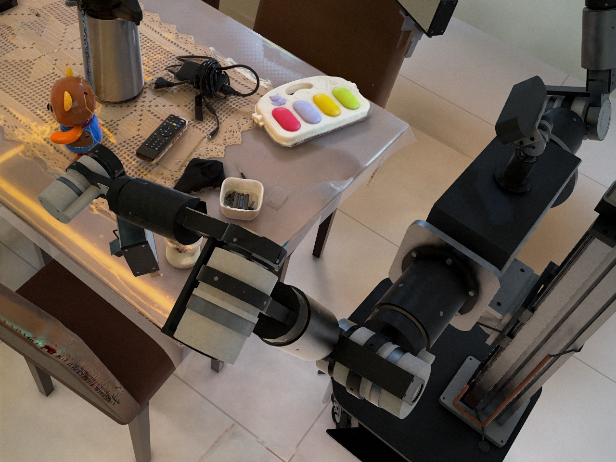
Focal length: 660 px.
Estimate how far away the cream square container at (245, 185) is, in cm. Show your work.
Physical span ≈ 8.7 cm
Edge pixels: (219, 196), (262, 201)
Span in pixels = sqrt((262 - 219)^2 + (201 - 196)^2) = 43 px
Depth = focal length * physical span / span in pixels = 660 * 8.7 / 43 = 133.5 cm
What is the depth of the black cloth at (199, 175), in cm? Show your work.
Physical span ≈ 9.2 cm
Edge pixels: (180, 175), (224, 175)
Span in pixels = 224 - 180 = 44 px
Depth = focal length * physical span / span in pixels = 660 * 9.2 / 44 = 138.0 cm
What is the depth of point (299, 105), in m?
1.545
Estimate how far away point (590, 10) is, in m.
1.426
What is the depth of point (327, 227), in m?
2.172
